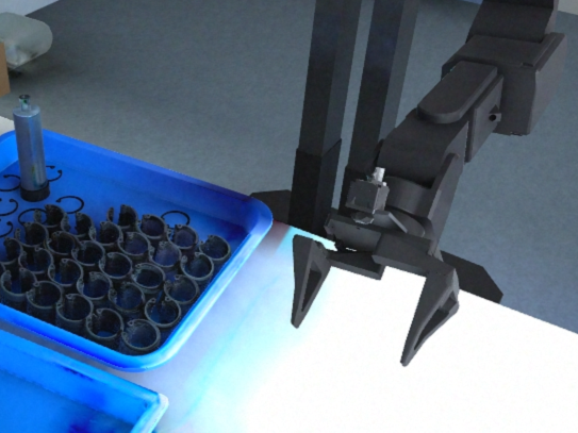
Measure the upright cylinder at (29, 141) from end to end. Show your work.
Physical size ≈ 12.2 cm
Edge pixels: (24, 94), (35, 190)
Apparent size = √((35 − 24)² + (190 − 94)²) = 97 px
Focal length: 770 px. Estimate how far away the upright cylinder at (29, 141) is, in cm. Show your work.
Distance from the camera = focal length × physical size ÷ apparent size = 770 × 12.2 ÷ 97 = 96.8 cm
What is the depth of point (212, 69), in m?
2.917
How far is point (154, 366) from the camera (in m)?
0.701
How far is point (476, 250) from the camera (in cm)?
209.9
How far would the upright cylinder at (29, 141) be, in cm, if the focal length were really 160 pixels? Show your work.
Distance from the camera = focal length × physical size ÷ apparent size = 160 × 12.2 ÷ 97 = 20.1 cm
